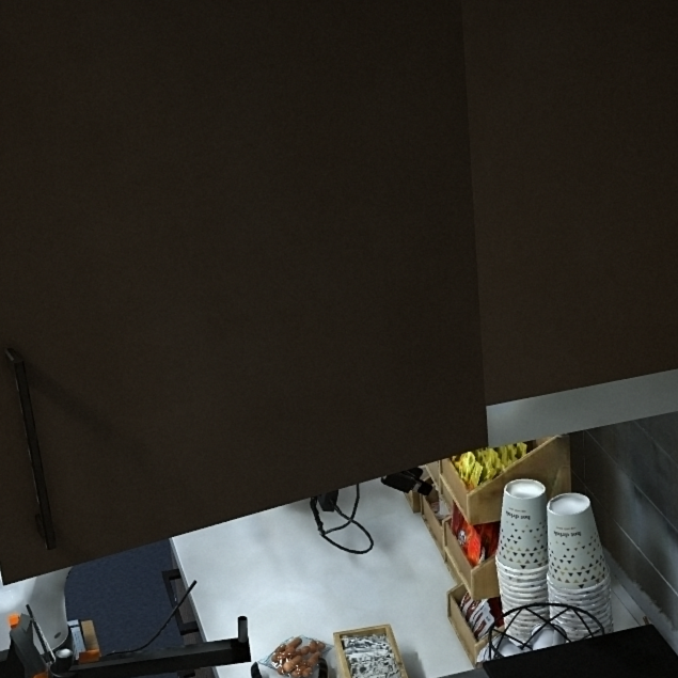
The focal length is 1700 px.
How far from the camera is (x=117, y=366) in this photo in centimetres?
173.8

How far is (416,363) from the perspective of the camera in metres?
1.891

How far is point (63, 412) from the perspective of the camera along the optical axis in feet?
5.674

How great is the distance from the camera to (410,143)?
1.794 metres

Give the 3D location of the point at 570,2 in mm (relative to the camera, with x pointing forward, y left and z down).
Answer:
(1794, -245, -356)

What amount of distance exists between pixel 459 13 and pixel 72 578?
10.400 ft

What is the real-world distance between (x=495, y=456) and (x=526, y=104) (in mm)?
810

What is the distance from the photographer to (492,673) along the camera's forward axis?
2.037 metres

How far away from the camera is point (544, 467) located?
2.481m

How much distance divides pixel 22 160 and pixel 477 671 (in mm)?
857

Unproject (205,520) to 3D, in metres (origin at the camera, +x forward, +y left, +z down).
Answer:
(1.843, 0.145, 0.197)

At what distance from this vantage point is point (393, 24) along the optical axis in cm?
173.9

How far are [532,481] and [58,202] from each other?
1009 mm

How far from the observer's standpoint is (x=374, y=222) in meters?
1.808

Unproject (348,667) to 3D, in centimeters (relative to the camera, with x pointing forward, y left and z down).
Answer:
(256.7, -1.5, 49.8)

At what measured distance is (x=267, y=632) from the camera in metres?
2.751

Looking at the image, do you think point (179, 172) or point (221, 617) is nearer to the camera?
point (179, 172)

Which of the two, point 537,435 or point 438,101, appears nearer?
point 438,101

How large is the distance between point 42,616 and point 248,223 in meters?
0.970

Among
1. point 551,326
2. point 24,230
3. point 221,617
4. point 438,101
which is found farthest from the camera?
point 221,617

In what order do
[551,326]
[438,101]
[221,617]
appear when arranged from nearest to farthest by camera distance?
[438,101], [551,326], [221,617]

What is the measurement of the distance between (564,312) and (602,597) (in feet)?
1.959

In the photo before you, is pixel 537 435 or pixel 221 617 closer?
pixel 537 435
